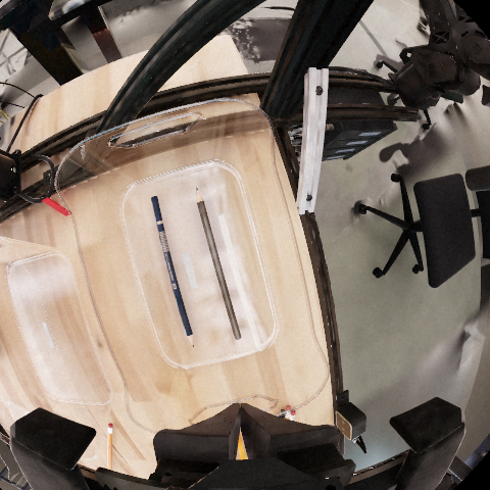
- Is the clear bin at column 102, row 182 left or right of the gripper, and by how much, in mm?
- left by 129 millimeters
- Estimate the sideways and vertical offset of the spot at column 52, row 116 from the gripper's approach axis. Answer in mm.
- left by 266 millimeters, then up by 308 millimeters
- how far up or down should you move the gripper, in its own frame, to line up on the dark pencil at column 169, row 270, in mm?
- up by 96 millimeters
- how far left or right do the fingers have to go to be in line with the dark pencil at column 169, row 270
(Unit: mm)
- left by 68 millimeters
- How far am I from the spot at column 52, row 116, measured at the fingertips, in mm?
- approx. 412 millimeters
